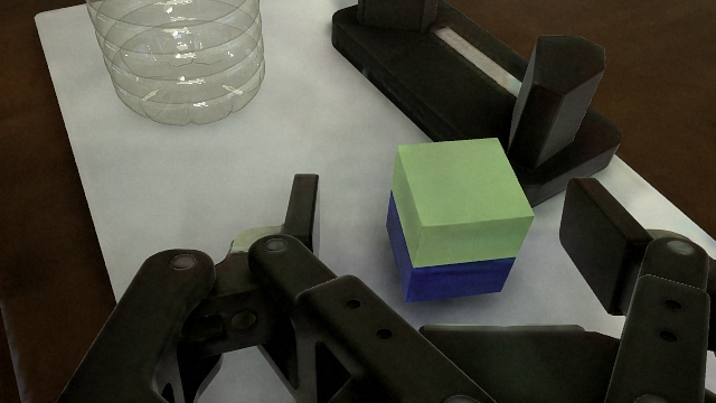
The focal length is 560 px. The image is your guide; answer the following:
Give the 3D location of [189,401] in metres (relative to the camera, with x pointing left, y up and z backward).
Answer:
(0.033, -0.039, -0.109)

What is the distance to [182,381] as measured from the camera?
11.4cm

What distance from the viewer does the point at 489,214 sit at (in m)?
0.151

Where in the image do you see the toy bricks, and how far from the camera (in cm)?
(449, 213), 15.0 cm

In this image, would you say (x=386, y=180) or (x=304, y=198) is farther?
(x=386, y=180)

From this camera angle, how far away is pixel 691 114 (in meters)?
0.267

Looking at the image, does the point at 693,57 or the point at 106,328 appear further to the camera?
the point at 693,57

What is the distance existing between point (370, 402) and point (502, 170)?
9.7 cm

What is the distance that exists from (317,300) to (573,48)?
0.151 metres

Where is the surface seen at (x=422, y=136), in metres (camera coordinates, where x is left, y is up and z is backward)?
(-0.027, 0.028, -0.237)

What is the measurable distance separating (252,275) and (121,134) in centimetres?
13.9

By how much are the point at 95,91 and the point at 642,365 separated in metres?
0.238

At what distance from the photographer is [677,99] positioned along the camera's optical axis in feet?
0.902

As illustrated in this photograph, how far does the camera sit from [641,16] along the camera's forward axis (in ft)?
1.072

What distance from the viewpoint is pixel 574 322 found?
0.181 meters

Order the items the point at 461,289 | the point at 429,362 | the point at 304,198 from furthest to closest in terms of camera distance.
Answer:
the point at 461,289
the point at 304,198
the point at 429,362

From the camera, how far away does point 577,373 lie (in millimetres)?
89

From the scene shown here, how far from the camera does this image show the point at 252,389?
16.1 cm
